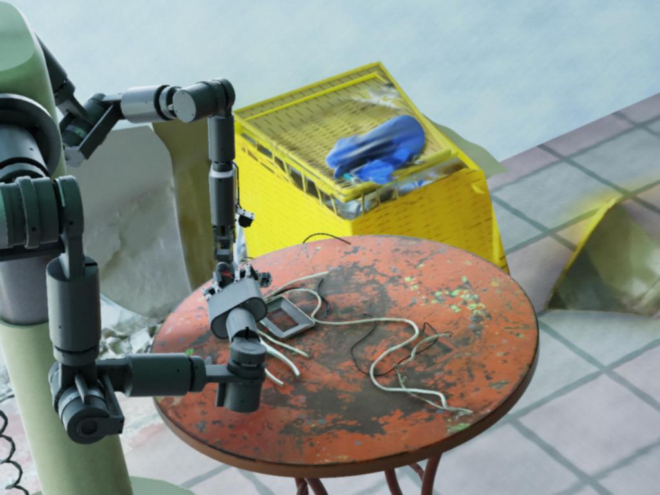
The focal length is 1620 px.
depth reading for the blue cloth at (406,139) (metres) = 3.65
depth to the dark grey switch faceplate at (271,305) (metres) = 3.02
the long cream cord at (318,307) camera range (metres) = 3.00
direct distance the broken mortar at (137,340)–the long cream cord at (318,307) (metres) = 1.34
